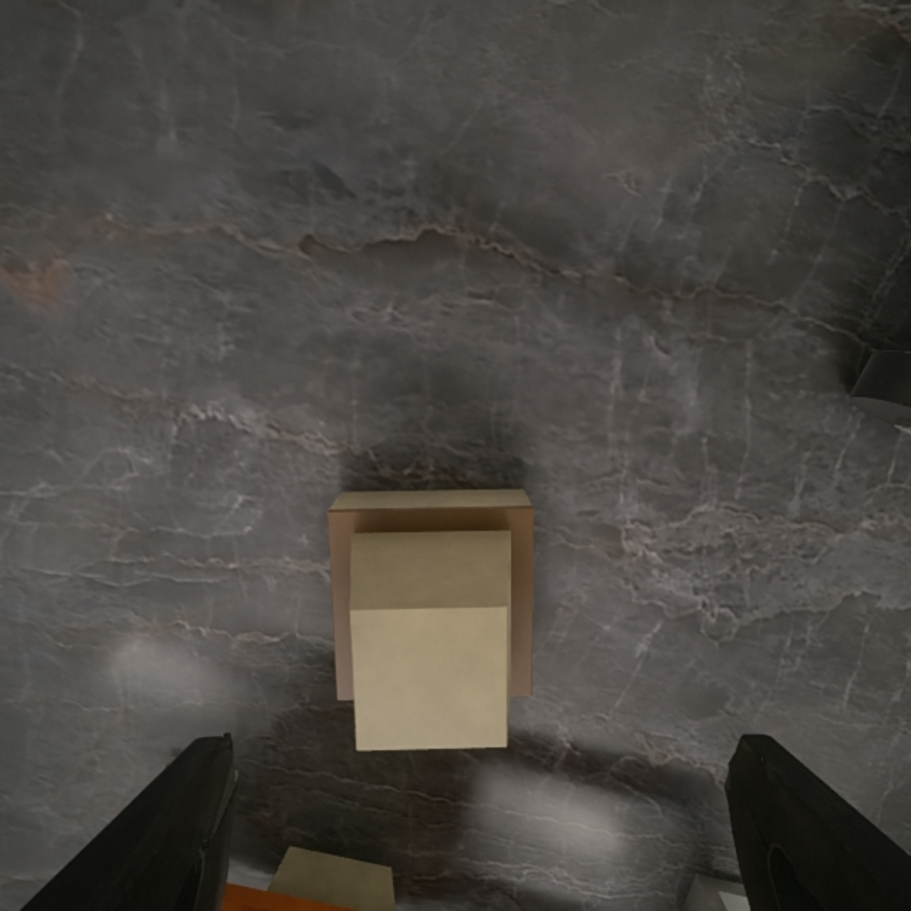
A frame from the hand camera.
How much should the end effector move right or left, up or down, and forward or back to get to the beige square container at [409, 571]?
1.4 centimetres to the left; 0.7 centimetres up; 4.2 centimetres forward.
Which do the jaws come closer to, the point at [857, 387] or the point at [893, 833]?
1) the point at [893, 833]
2) the point at [857, 387]
2
Do you need to move left to be aligned with the point at [130, 615]?
1) No
2) Yes
2
What distance along the pointing axis separates the jaws from the point at [130, 615]?
1) 7.1 centimetres
2) 3.8 centimetres
1
